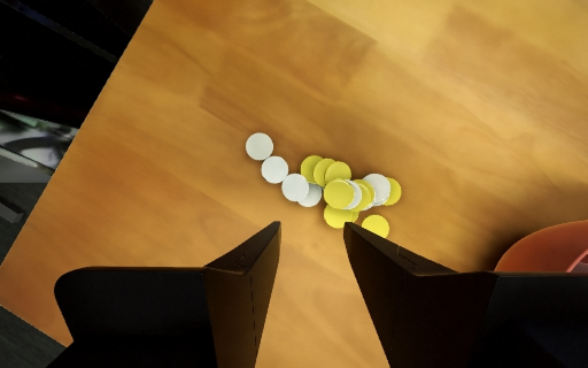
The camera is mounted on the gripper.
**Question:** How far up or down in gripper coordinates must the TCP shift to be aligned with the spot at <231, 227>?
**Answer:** The gripper's vertical error to the spot at <231, 227>, expressed in its own frame, is 4.2 centimeters down.

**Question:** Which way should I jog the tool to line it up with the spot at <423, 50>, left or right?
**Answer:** That's right.

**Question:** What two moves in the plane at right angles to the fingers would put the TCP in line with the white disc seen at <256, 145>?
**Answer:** Move 5.1 centimeters left and 4.2 centimeters up to align with the white disc seen at <256, 145>.

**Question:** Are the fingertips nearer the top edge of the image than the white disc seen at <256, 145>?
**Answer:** No.

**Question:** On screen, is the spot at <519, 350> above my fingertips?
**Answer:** No.

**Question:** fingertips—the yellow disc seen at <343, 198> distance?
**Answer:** Around 7.5 centimeters to the yellow disc seen at <343, 198>.

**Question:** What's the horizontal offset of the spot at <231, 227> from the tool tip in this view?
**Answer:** 7.9 centimeters left, approximately.

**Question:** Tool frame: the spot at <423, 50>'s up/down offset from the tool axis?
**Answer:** Move 13.8 centimeters up.

